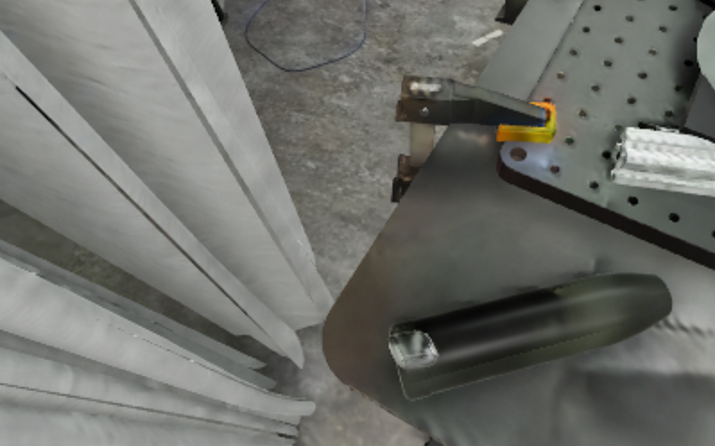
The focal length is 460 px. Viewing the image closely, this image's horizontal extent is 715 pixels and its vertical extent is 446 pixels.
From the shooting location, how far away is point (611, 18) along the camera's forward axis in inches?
13.47

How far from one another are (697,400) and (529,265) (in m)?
0.115

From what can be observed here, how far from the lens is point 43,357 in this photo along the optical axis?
0.392 m

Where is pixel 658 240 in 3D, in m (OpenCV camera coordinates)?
(0.187, 0.011, 0.267)

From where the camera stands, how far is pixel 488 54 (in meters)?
1.659

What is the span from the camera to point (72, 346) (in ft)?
1.332

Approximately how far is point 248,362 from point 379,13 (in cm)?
137.4

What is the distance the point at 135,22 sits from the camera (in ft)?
1.264

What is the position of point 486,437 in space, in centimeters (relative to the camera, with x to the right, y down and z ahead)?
(7.0, 11.5, 23.6)

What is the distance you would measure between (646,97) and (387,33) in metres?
1.576

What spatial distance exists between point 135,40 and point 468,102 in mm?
278

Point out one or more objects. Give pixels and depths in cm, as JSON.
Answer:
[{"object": "dark olive-green cylinder", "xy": [590, 300], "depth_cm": 22.4}]

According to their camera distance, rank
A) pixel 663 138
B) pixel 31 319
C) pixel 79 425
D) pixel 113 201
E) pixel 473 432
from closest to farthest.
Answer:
pixel 473 432 → pixel 663 138 → pixel 31 319 → pixel 79 425 → pixel 113 201

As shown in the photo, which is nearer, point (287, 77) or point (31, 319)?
point (31, 319)

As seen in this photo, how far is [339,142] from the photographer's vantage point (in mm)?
1543

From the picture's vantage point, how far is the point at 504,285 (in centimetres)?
27.4

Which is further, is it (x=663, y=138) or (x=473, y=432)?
(x=663, y=138)

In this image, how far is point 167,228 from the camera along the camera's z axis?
1.714 feet
